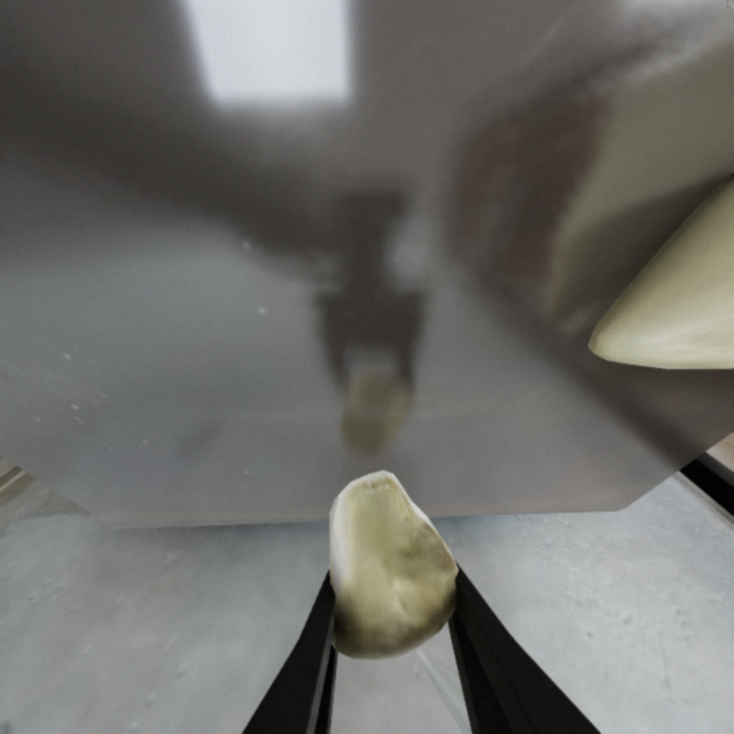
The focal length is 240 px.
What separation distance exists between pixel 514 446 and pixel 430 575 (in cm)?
8.0

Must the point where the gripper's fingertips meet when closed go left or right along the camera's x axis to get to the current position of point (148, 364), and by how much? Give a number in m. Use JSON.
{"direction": "left", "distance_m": 0.091}

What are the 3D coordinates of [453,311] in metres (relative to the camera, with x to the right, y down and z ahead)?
(0.029, -0.019, 0.079)

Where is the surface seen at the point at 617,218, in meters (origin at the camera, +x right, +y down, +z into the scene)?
(0.068, -0.040, 0.064)

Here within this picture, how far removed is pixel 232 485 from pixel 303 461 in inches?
2.00

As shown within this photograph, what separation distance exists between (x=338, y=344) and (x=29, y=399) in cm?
13.0

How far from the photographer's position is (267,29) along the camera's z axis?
0.044m

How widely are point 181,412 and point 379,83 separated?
0.126 meters

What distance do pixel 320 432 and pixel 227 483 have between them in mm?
73

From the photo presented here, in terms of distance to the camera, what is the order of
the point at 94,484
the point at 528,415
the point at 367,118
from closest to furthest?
the point at 367,118 < the point at 528,415 < the point at 94,484

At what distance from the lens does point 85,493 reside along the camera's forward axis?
141 mm

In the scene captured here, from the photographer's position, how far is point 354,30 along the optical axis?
45mm

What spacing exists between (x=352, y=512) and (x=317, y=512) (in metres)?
0.091

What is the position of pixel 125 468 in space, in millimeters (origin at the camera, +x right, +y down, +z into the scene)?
(-129, 54, 126)

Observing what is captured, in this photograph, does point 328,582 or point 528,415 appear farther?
point 528,415

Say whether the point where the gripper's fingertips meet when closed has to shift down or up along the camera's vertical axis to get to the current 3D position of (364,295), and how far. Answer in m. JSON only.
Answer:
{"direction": "up", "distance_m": 0.105}

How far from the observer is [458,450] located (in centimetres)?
12.5

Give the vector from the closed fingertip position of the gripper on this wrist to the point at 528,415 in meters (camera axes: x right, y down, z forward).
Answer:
(0.066, -0.060, 0.013)

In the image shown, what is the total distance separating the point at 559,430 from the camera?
0.118 metres

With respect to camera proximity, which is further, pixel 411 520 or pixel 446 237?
pixel 411 520

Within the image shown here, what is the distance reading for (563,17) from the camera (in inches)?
1.74

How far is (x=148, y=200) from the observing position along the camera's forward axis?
59 mm

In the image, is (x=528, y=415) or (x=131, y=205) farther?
(x=528, y=415)

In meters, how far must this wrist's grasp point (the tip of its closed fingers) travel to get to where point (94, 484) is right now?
0.171

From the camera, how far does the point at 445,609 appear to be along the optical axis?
3.00 inches

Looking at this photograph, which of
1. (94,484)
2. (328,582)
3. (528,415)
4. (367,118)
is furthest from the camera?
(94,484)

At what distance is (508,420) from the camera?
0.112 meters
